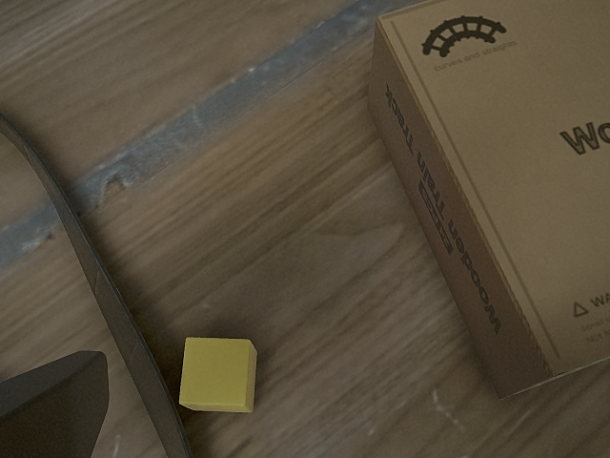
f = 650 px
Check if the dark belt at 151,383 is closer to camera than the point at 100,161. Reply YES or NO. YES
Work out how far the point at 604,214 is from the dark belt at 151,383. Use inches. 7.0 in
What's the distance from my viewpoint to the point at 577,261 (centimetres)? 21.2 cm
